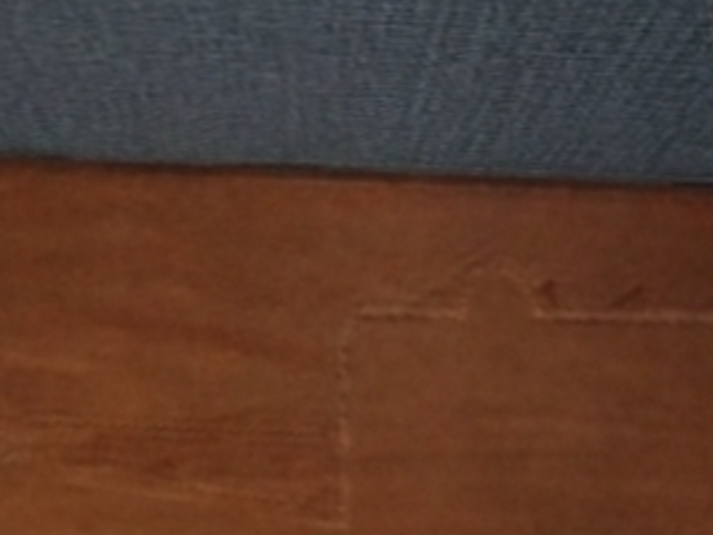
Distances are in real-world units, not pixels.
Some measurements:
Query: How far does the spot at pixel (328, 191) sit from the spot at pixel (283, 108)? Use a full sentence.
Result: The spot at pixel (283, 108) and the spot at pixel (328, 191) are 46 mm apart.
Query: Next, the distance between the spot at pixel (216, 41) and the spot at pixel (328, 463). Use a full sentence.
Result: The distance of the spot at pixel (216, 41) from the spot at pixel (328, 463) is about 164 mm.
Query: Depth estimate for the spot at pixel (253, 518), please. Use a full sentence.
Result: The range from the camera to the spot at pixel (253, 518) is 402 mm.
